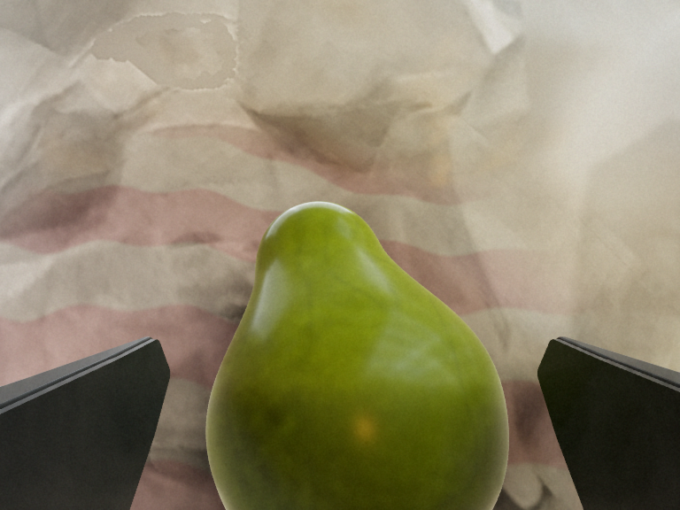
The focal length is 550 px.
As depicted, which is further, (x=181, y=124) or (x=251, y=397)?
(x=181, y=124)

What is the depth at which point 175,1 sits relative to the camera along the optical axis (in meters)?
0.18

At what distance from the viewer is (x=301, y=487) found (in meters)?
0.10

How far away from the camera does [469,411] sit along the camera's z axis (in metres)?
0.10

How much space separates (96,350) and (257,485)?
0.251ft

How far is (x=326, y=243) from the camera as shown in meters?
0.13

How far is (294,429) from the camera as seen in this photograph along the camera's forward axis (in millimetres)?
96

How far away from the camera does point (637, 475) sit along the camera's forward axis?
2.95 inches

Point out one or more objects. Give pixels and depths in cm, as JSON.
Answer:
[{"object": "green pear", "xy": [297, 388], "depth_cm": 9.9}]

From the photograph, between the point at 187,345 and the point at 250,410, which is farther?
the point at 187,345

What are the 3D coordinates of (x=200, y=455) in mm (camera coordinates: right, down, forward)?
(-37, 54, 147)

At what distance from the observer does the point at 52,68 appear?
0.17 m

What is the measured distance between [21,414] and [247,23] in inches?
6.09

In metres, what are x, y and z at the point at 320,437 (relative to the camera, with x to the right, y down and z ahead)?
(-0.003, 0.032, 0.095)

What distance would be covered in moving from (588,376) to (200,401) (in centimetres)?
10.2

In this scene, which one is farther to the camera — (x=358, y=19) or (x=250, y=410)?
(x=358, y=19)

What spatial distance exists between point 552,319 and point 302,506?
89 millimetres

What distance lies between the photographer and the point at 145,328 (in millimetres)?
156
